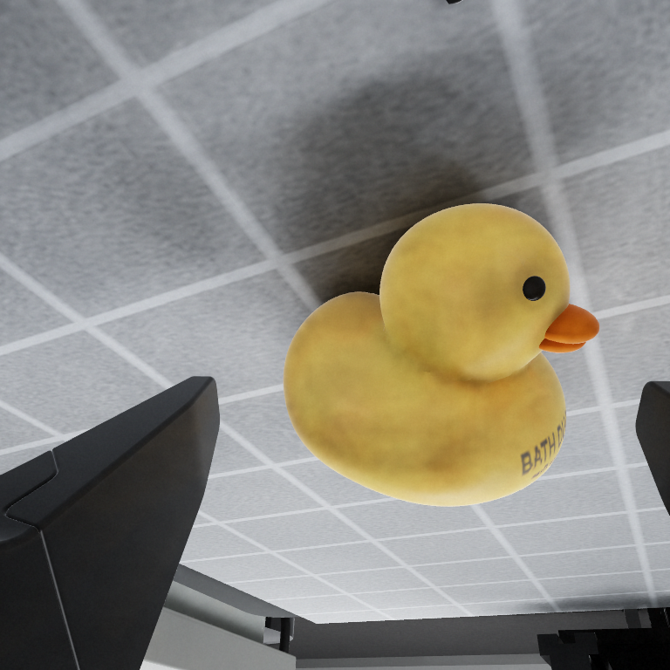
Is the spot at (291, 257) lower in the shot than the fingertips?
no
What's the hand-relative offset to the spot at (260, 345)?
left: 3 cm; up: 0 cm; forward: 2 cm
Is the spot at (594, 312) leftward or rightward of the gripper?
right
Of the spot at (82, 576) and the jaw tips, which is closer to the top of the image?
the jaw tips
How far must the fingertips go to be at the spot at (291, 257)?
4 cm
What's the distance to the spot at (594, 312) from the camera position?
12 cm
